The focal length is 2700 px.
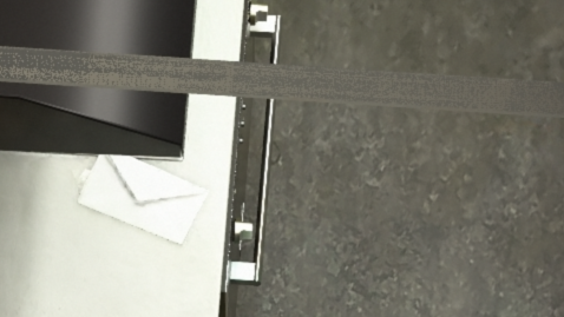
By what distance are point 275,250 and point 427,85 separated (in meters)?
2.880

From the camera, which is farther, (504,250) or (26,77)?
(504,250)

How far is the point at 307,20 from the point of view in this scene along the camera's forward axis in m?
4.863

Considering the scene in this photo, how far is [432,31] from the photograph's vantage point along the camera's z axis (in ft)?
15.942

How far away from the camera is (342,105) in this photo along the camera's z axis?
480.1cm

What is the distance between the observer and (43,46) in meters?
3.098

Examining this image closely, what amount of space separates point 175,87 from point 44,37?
50.99 inches

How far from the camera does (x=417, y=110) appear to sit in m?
4.800

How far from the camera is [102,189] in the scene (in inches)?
149.49

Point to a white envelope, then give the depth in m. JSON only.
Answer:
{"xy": [131, 186], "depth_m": 3.791}

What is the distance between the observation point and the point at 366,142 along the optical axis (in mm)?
4775

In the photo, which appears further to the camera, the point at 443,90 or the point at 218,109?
the point at 218,109

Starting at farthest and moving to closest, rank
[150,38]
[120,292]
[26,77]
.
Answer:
[120,292] → [150,38] → [26,77]

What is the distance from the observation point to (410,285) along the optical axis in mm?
4674

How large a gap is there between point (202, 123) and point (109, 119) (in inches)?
28.76

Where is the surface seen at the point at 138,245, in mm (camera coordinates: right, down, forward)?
(-200, 122, 3770)

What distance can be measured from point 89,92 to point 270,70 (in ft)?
4.260

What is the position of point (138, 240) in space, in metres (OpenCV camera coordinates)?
(-0.201, 0.116, 3.773)
